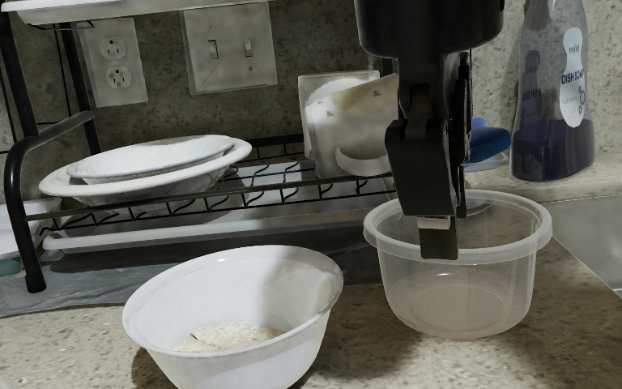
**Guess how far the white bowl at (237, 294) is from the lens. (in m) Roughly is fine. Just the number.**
0.44

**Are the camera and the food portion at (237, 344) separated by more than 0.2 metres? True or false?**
True.

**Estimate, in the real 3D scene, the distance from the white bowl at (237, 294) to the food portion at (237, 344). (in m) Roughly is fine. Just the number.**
0.05

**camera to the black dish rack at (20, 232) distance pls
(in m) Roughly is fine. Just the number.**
0.55

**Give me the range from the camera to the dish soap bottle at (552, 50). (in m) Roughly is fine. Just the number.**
0.68

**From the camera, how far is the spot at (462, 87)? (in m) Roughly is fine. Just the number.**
0.30

